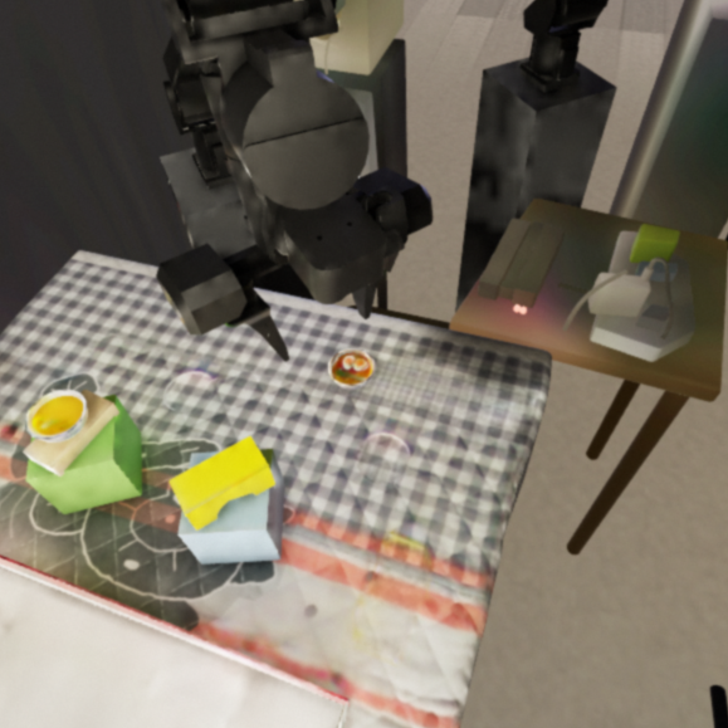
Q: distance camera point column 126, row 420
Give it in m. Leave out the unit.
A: 0.466
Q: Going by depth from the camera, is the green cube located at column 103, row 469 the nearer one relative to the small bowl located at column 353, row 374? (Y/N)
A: Y
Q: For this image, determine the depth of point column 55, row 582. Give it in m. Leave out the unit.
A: 0.389
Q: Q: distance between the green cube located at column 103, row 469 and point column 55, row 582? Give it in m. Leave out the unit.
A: 0.078
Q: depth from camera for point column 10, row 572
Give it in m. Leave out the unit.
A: 0.428
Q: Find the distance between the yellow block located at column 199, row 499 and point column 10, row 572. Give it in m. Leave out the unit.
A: 0.178
